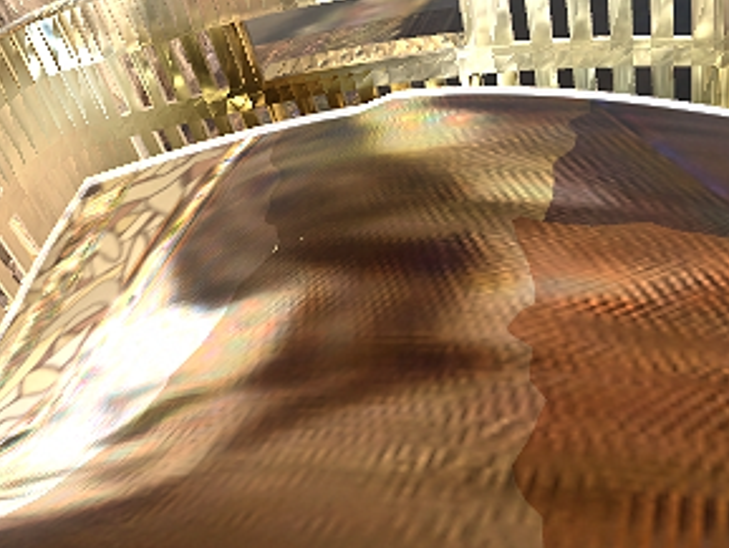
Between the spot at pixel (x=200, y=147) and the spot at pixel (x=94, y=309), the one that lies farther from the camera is the spot at pixel (x=200, y=147).
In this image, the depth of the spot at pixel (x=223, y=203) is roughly 249 mm.
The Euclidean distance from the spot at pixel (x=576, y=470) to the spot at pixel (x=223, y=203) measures 165 mm.
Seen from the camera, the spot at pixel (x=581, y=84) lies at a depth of 266 mm.
